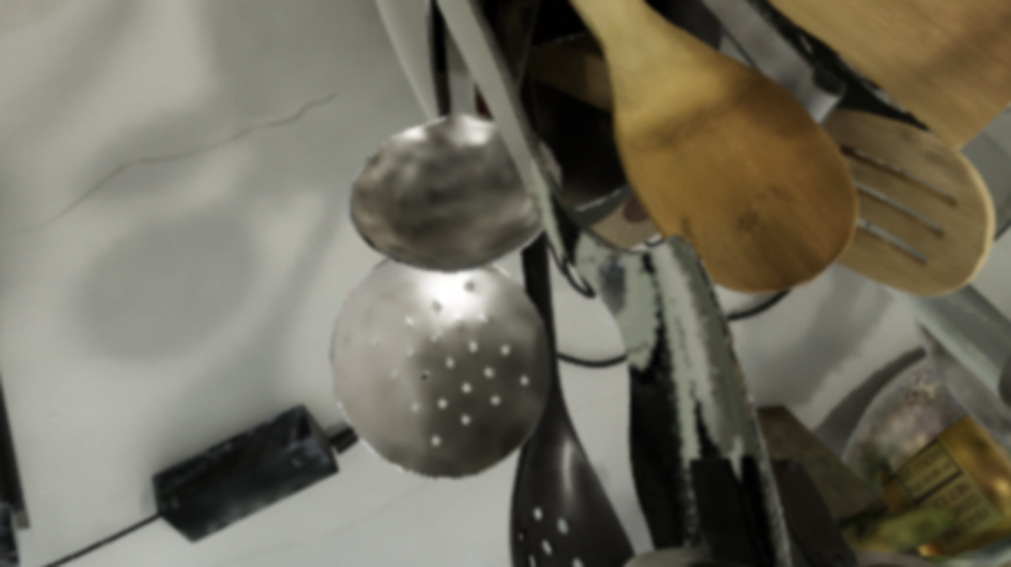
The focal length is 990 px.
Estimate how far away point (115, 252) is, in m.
0.529
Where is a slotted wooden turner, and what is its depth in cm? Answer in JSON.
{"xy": [971, 196], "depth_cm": 31.2}
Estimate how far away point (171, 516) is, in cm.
63.9
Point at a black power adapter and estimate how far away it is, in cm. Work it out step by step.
Pixel: (281, 447)
Edge pixels: (226, 441), (260, 510)
Apparent span = sqrt((260 - 226)^2 + (510 - 441)^2) = 77 px
Actual span ≈ 5.4 cm
Distance from the camera = focal length * actual span / apparent span = 990 * 5.4 / 77 = 69.4 cm
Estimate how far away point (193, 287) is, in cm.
56.4
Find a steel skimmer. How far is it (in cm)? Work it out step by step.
Pixel: (393, 424)
Edge pixels: (329, 363), (551, 377)
Apparent span = sqrt((551 - 329)^2 + (377 - 363)^2) = 222 px
Actual span ≈ 8.4 cm
Distance from the camera = focal length * actual span / apparent span = 990 * 8.4 / 222 = 37.5 cm
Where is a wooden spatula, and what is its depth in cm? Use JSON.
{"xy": [942, 52], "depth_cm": 27.3}
